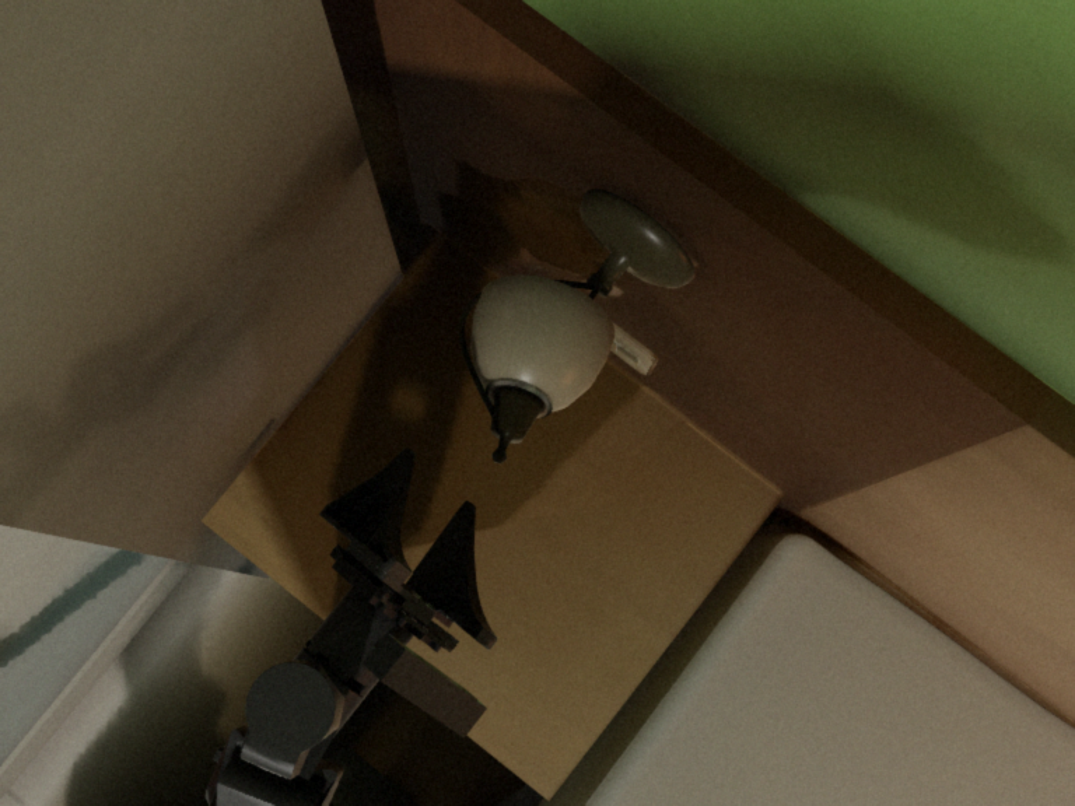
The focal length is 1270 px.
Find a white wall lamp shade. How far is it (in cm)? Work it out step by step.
Location: (536, 356)
Endpoints: (471, 378), (614, 338)
Apparent size = √((614 − 471)² + (378 − 338)²) = 148 px
True size ≈ 11.5 cm
Depth = focal length × true size ÷ apparent size = 1270 × 11.5 ÷ 148 = 98.7 cm
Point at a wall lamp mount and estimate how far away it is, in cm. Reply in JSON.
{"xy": [655, 253], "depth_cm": 95.5}
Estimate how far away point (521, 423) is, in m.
0.946
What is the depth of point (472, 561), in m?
0.950
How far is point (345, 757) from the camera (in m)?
1.812
